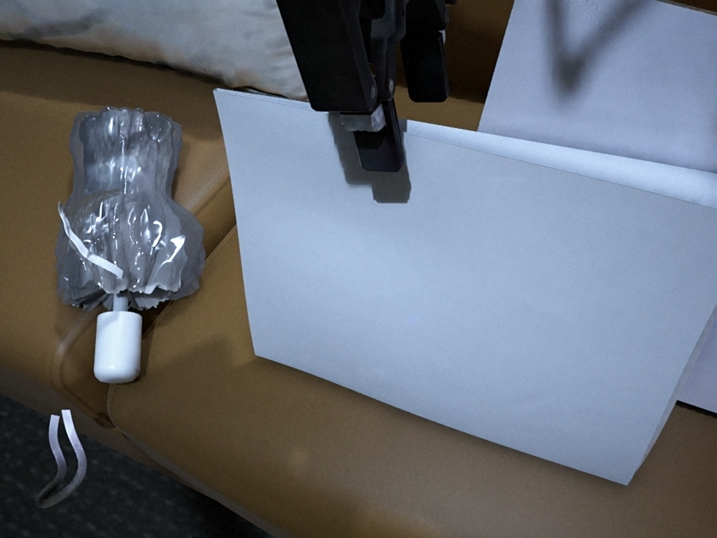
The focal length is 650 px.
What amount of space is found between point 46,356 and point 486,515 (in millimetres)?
383

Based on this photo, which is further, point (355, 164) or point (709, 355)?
point (709, 355)

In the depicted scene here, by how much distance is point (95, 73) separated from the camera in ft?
2.461

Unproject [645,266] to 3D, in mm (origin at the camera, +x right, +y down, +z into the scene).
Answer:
(140, -1, 317)

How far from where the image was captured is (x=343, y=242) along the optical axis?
0.411 metres

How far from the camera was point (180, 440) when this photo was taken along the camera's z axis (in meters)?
0.525

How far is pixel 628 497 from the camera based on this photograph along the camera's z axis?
1.450 ft

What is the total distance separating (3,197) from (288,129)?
395 millimetres

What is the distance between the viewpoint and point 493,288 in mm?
372

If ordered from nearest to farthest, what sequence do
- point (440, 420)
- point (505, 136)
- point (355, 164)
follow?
1. point (505, 136)
2. point (355, 164)
3. point (440, 420)

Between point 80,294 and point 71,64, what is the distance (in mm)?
361

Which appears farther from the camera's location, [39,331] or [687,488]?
[39,331]

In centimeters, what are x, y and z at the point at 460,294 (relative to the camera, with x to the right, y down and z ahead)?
(6.1, 1.5, 38.6)

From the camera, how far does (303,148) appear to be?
37.9 centimetres

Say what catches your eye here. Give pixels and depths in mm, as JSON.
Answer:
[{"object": "clear folded umbrella", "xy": [118, 260], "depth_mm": 541}, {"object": "white flat box", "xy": [561, 367], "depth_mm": 383}]

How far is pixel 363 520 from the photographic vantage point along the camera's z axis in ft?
1.542

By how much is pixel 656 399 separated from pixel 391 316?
162mm

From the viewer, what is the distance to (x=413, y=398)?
18.29 inches
